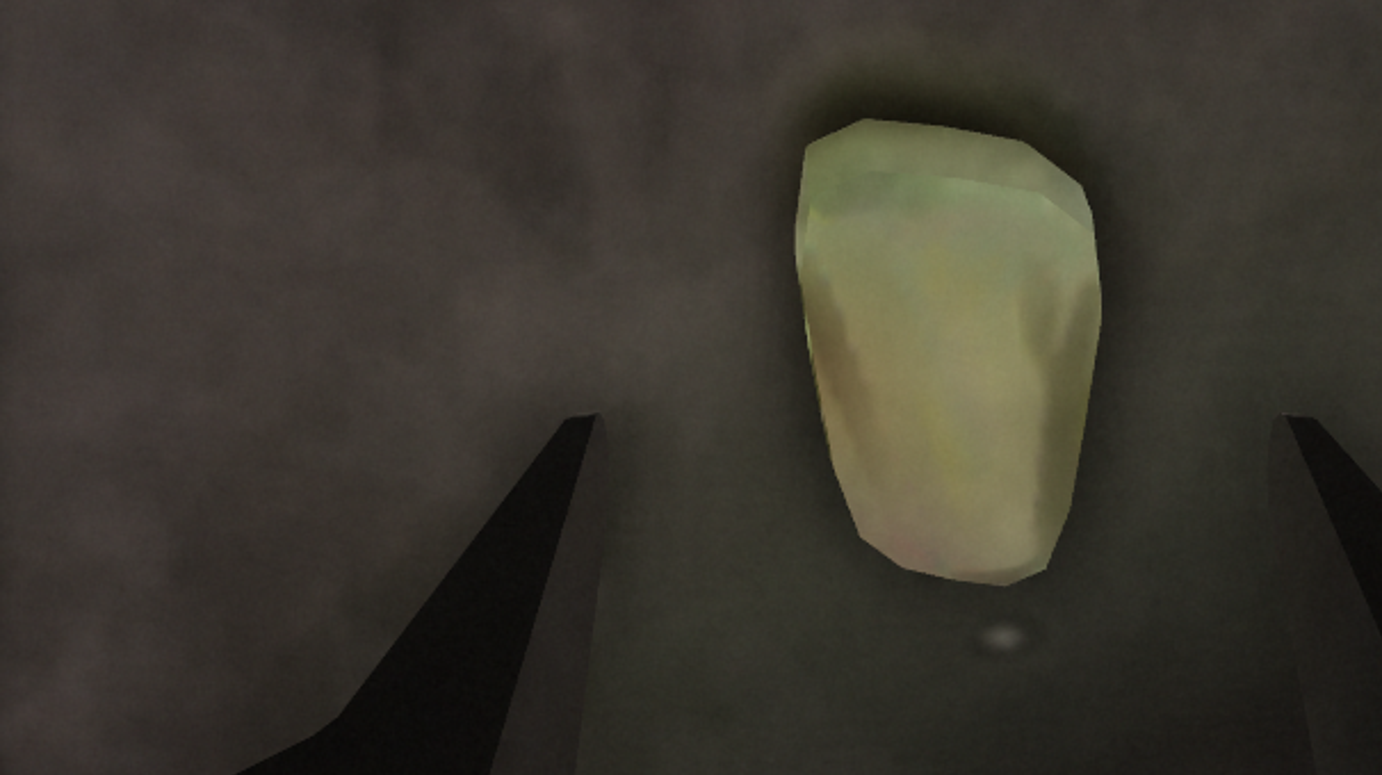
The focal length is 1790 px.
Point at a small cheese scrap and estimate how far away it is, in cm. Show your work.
Position in the image: (947, 472)
Endpoints: (807, 339), (1094, 368)
Apparent span = sqrt((1094 - 807)^2 + (368 - 339)^2) = 288 px
Real span: about 1.8 cm
Distance from the camera = focal length * real span / apparent span = 1790 * 1.8 / 288 = 11.2 cm
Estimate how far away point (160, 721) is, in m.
0.133
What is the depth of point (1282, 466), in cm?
10.0
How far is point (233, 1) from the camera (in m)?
0.096
